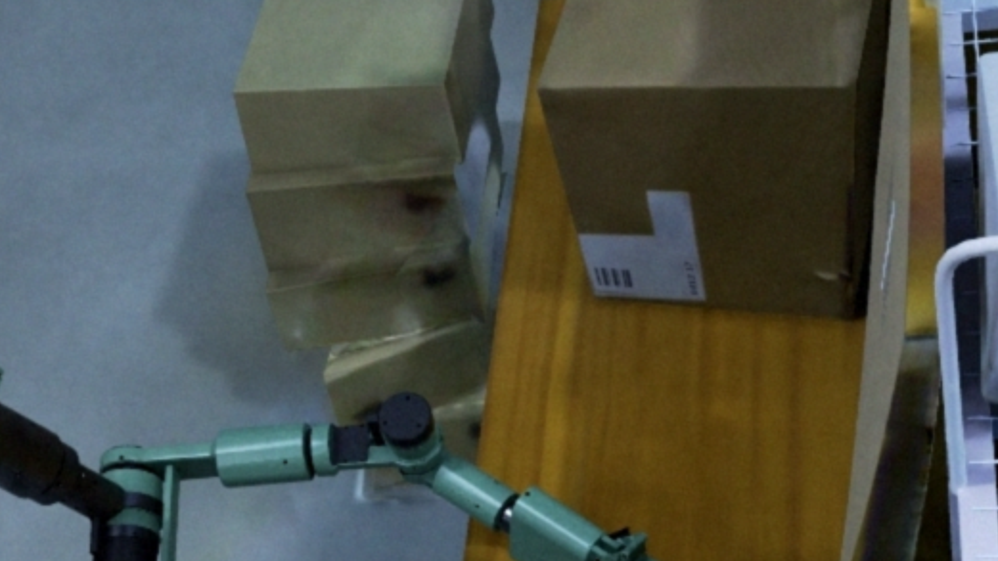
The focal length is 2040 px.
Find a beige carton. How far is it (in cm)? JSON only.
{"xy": [407, 23], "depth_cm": 315.6}
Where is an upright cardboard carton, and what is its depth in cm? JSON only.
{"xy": [916, 119], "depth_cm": 142.3}
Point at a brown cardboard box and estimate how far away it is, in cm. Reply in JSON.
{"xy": [717, 188], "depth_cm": 224.5}
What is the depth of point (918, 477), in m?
1.42
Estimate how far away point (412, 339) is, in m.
3.32
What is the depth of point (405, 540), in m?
3.33
